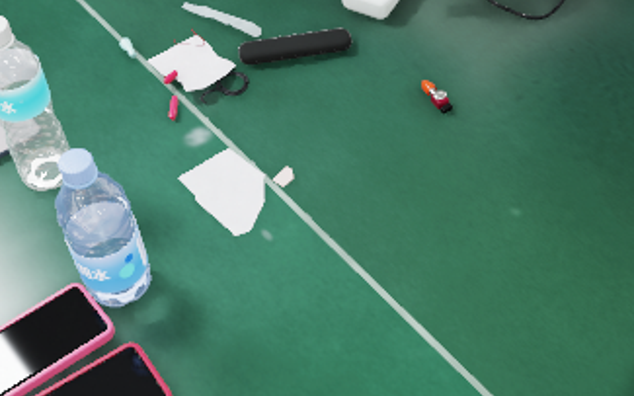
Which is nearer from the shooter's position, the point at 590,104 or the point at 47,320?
the point at 47,320

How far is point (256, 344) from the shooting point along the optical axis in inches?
40.08

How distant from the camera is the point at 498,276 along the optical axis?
1.057 metres

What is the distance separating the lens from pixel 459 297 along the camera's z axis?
1.042 meters

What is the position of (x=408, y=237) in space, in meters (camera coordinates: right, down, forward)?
(0.100, 0.042, 1.093)

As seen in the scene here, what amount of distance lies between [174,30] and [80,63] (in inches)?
4.94

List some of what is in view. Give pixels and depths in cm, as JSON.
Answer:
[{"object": "white paper scrap", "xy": [235, 205], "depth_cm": 112.8}]

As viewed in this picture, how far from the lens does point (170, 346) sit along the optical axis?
102.1 centimetres

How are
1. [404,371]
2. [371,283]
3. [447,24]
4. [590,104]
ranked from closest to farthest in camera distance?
1. [404,371]
2. [371,283]
3. [590,104]
4. [447,24]

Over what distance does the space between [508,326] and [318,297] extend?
7.74 inches

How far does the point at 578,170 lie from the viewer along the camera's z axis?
1.142 meters

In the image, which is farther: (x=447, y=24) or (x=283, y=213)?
(x=447, y=24)

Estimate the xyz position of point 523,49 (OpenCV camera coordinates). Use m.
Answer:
(0.261, -0.187, 1.268)

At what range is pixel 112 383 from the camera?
38.66 inches

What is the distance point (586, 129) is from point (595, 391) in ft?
1.132

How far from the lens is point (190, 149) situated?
1186 millimetres

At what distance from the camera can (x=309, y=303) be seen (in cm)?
104.6

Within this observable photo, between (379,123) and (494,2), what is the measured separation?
0.252 meters
